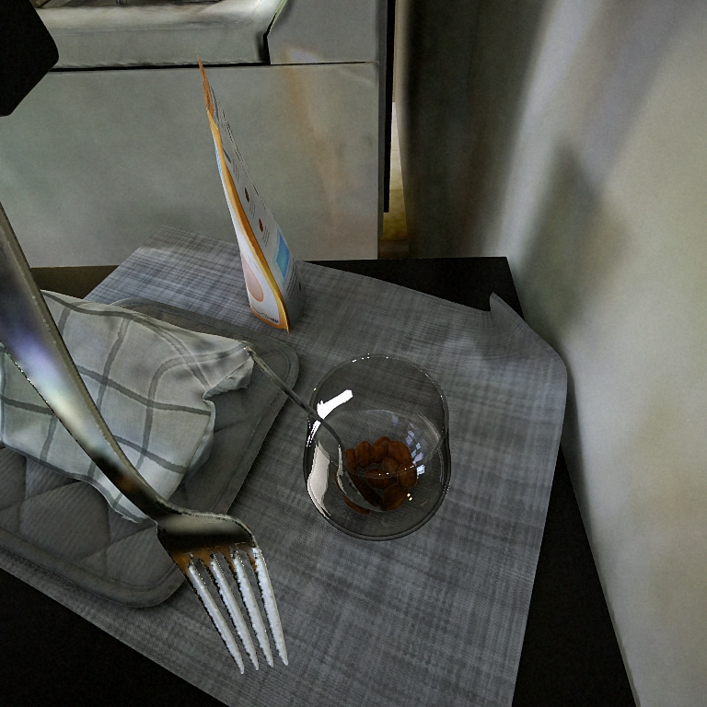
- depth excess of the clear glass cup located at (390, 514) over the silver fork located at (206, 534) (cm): 11
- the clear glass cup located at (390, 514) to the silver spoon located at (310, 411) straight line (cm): 7
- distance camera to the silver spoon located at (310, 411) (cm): 20
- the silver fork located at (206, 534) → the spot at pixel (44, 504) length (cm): 26
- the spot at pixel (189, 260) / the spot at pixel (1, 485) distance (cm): 25
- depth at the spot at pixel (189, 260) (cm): 45
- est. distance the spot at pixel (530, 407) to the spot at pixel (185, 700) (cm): 28
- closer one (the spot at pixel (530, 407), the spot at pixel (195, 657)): spot at pixel (195, 657)
